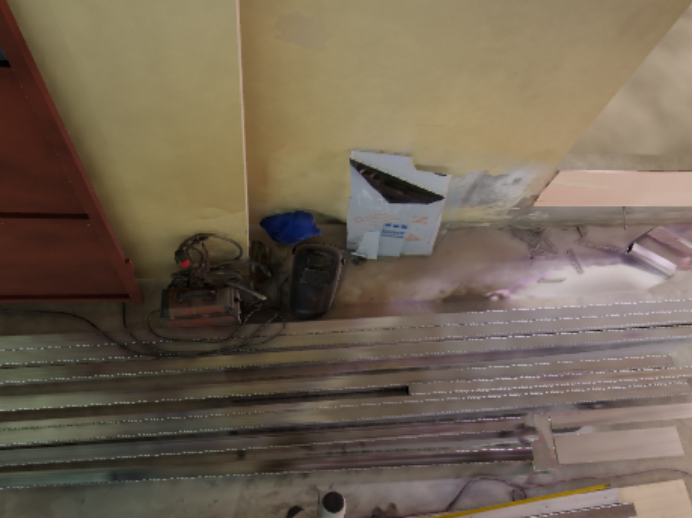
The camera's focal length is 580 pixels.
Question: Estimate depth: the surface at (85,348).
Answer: 2.26 metres

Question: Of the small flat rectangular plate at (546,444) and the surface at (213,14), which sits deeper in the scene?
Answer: the small flat rectangular plate at (546,444)

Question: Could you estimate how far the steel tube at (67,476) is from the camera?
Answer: 2.08 metres

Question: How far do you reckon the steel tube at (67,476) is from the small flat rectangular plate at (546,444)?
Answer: 1.80 metres

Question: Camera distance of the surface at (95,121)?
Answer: 1.48 metres

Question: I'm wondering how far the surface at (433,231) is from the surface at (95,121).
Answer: 1.45 metres

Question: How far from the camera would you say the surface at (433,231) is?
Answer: 2.50 metres

